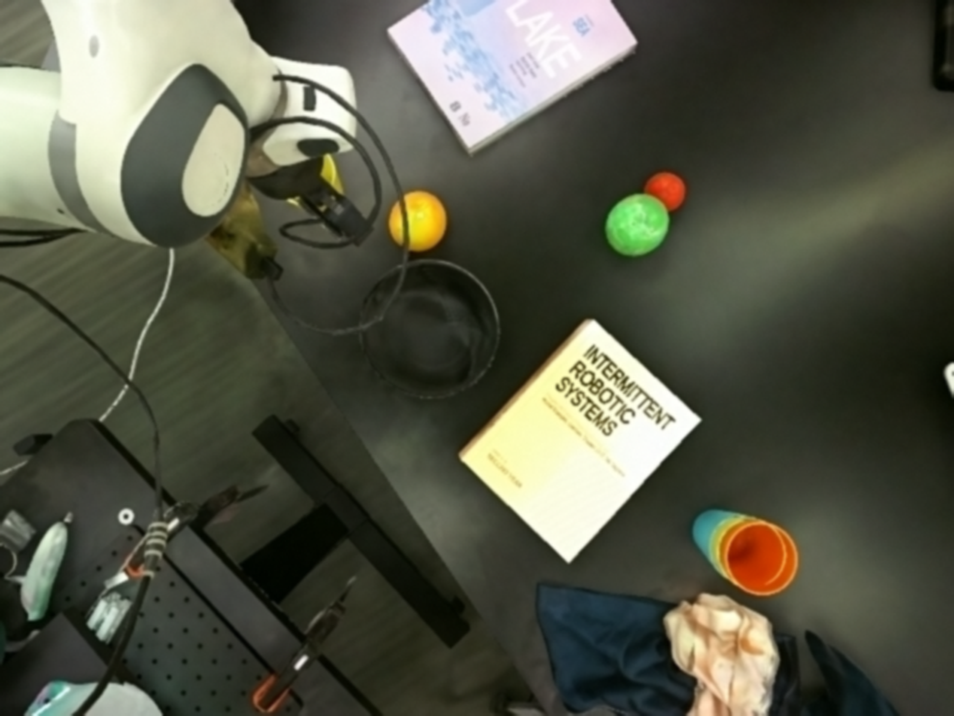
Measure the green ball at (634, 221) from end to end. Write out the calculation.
True size: about 7.1 cm
Endpoints: (617, 204), (657, 244)
Size in pixels = sqrt((657 - 617)^2 + (244 - 204)^2) = 57 px
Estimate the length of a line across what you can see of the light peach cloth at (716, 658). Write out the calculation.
True size: about 11.4 cm
Endpoints: (679, 667), (776, 644)
Size in pixels = sqrt((776 - 679)^2 + (667 - 644)^2) = 100 px
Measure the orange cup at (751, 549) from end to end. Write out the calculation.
True size: about 8.3 cm
Endpoints: (730, 528), (786, 584)
Size in pixels = sqrt((786 - 730)^2 + (584 - 528)^2) = 79 px
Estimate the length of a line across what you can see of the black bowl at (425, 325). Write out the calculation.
True size: about 16.4 cm
Endpoints: (396, 389), (474, 277)
Size in pixels = sqrt((474 - 396)^2 + (389 - 277)^2) = 136 px
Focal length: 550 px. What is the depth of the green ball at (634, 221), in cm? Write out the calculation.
Distance = focal length * true size / size in pixels = 550 * 7.1 / 57 = 68.5 cm
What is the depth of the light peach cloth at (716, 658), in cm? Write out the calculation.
Distance = focal length * true size / size in pixels = 550 * 11.4 / 100 = 62.7 cm
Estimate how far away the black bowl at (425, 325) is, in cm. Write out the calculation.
Distance = focal length * true size / size in pixels = 550 * 16.4 / 136 = 66.3 cm
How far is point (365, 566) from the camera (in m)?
1.440
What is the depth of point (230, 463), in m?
1.464
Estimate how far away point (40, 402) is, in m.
1.485
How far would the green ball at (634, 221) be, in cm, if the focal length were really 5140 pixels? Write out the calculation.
Distance = focal length * true size / size in pixels = 5140 * 7.1 / 57 = 640.2 cm
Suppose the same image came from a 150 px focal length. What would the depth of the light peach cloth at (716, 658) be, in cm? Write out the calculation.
Distance = focal length * true size / size in pixels = 150 * 11.4 / 100 = 17.1 cm
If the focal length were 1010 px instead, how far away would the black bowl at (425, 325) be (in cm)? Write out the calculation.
Distance = focal length * true size / size in pixels = 1010 * 16.4 / 136 = 121.8 cm
